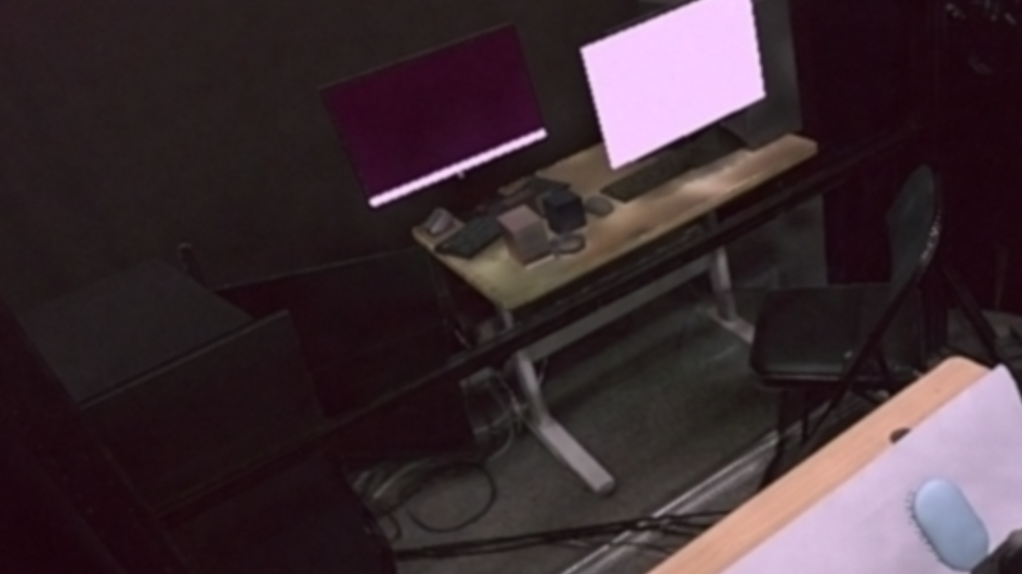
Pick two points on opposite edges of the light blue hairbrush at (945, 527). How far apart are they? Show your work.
Real size ≈ 7.3 cm
Opposite edges: (925, 543), (971, 507)
Apparent size = √((971 − 925)² + (543 − 507)²) = 58 px
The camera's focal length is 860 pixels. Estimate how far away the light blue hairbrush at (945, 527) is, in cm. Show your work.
Depth = focal length × real size ÷ apparent size = 860 × 7.3 ÷ 58 = 108.2 cm
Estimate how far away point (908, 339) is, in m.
2.054
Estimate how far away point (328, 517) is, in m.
2.049
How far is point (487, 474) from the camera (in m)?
2.600
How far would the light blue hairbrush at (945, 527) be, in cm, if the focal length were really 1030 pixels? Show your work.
Depth = focal length × real size ÷ apparent size = 1030 × 7.3 ÷ 58 = 129.6 cm
